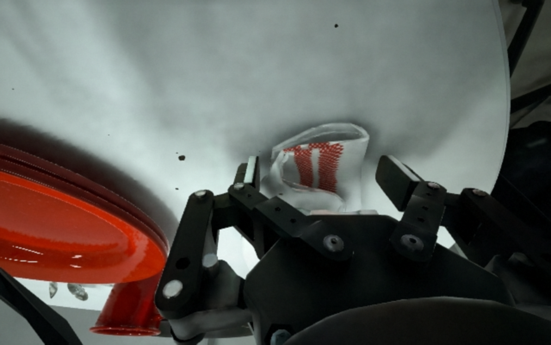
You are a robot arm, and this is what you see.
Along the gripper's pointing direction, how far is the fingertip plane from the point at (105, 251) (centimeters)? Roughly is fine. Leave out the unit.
3
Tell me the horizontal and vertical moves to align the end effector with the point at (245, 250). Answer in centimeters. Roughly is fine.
left by 6 and down by 11
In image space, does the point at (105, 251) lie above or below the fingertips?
below
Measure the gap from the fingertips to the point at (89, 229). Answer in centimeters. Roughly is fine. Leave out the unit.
24
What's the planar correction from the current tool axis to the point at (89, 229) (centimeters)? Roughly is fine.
left by 22 and down by 8
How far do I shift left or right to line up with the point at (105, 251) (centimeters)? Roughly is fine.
left by 24
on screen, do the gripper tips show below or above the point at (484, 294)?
above
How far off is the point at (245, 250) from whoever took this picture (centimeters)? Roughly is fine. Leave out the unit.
23
